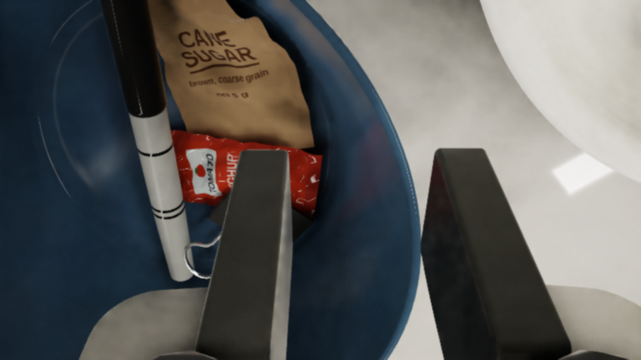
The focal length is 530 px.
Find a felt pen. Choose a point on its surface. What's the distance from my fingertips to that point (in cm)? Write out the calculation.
Where the fingertips would meet: at (358, 202), depth: about 8.6 cm
Felt pen: at (175, 229), depth: about 19.8 cm
Ahead = object depth - fingertip depth = 19.8 - 8.6 = 11.2 cm
Right of the fingertips: about -6.0 cm
Down from the fingertips: about 1.5 cm
Distance = sqrt(ahead^2 + right^2 + down^2) = sqrt(11.2^2 + (-6.0)^2 + 1.5^2) = 12.8 cm
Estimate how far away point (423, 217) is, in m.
0.201
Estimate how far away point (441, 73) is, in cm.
17.3
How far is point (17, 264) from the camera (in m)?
0.202
